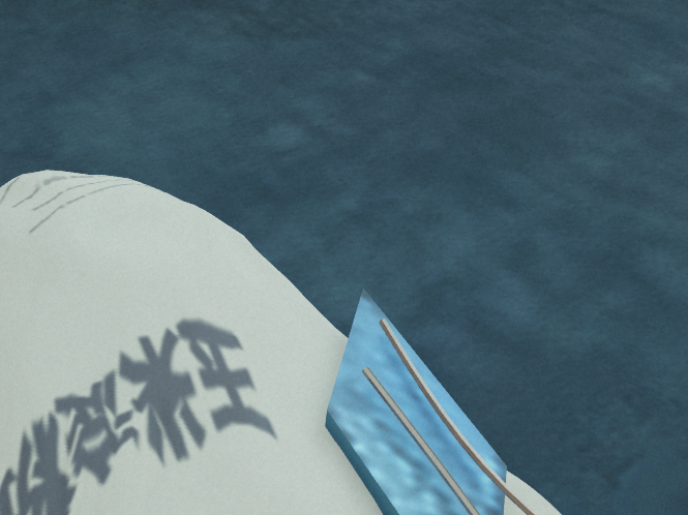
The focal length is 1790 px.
Q: Does pixel [468, 31] fall at a range of less than 140 centimetres from the camera? Return a boolean.
A: true
Q: Does pixel [576, 506] fall at a range of less than 20 centimetres from the camera? Return a boolean.
A: false
Q: Does pixel [319, 365] fall at a range of less than 10 centimetres from the camera? Return a boolean.
A: false
Q: Does pixel [649, 204] fall at a range of less than 90 centimetres from the camera? Return a boolean.
A: true
